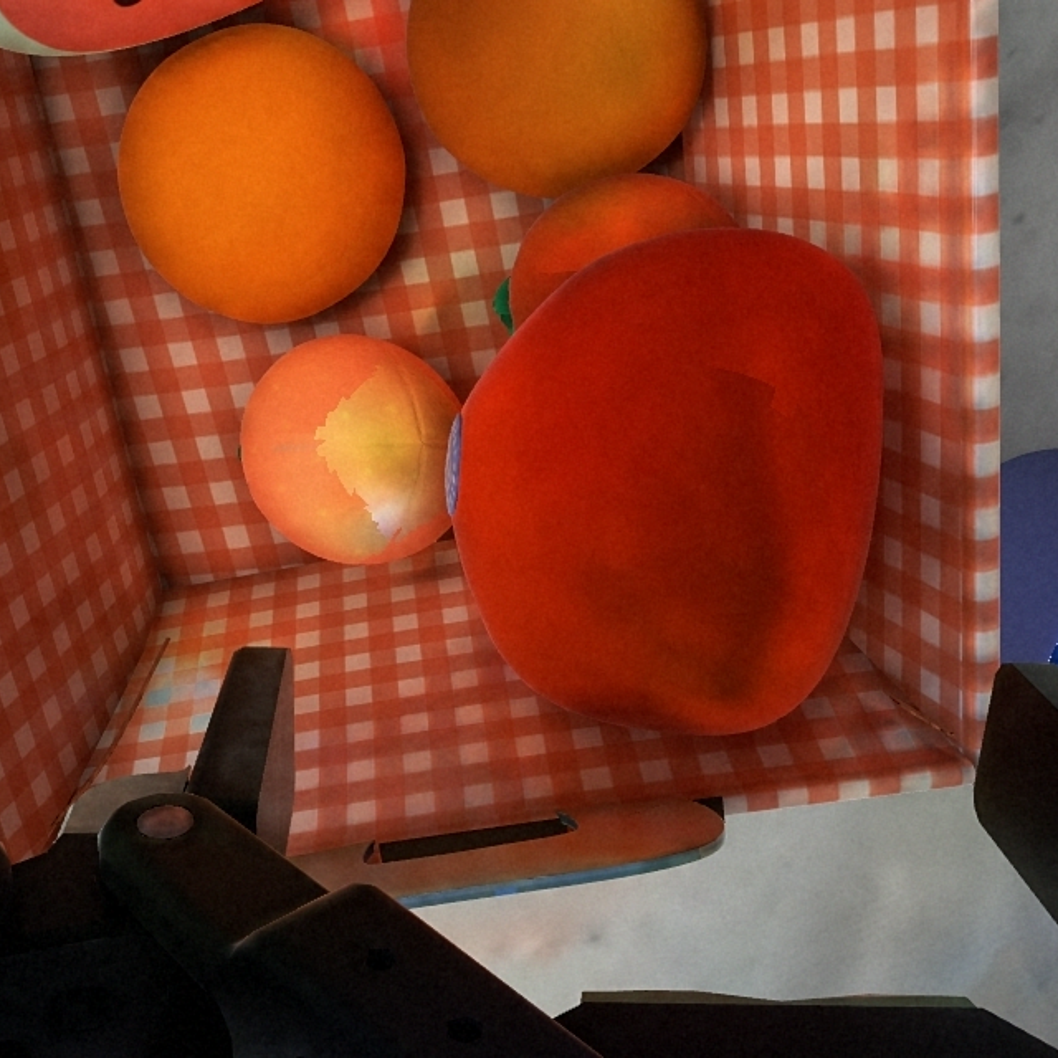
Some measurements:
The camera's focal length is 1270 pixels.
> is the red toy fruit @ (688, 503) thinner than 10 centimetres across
Yes
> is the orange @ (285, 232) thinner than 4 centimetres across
No
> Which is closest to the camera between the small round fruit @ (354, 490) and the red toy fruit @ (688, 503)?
The red toy fruit
